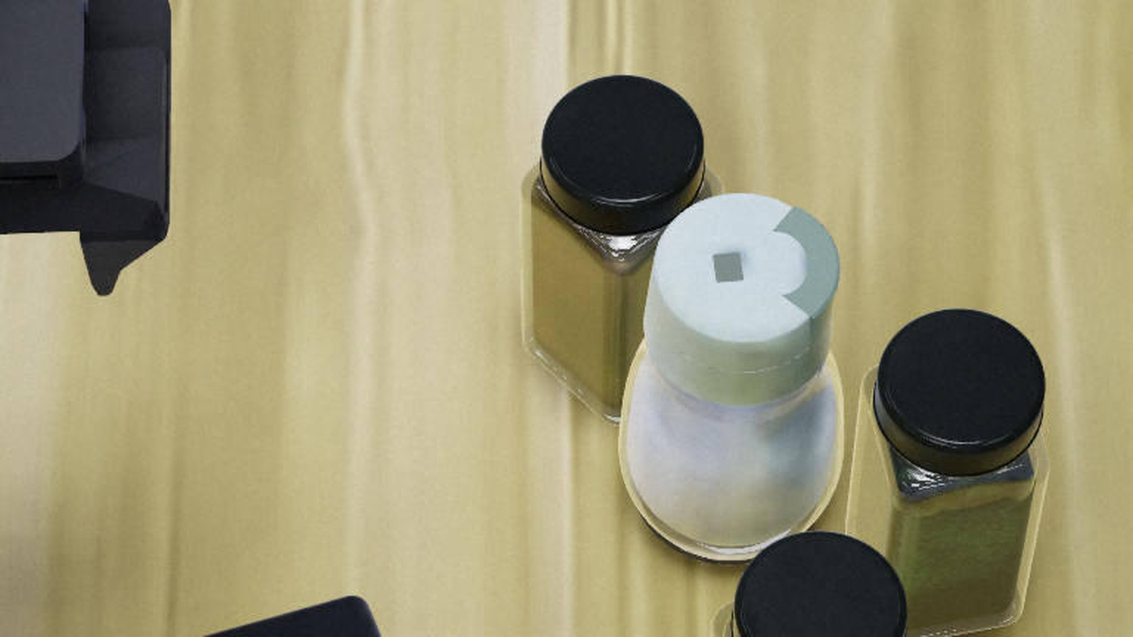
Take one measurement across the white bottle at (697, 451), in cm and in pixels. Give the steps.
True span ≈ 6.0 cm
Endpoints: (618, 447), (842, 461)
Span in the image = √((842 − 618)² + (461 − 447)²) = 224 px
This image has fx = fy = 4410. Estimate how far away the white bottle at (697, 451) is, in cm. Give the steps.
Depth = focal length × true span ÷ span in the image = 4410 × 6.0 ÷ 224 = 118.1 cm
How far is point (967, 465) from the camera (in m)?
1.109
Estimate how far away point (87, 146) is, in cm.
99.9
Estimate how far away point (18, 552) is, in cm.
120.8
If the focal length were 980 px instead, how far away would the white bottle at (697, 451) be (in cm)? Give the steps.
Depth = focal length × true span ÷ span in the image = 980 × 6.0 ÷ 224 = 26.2 cm
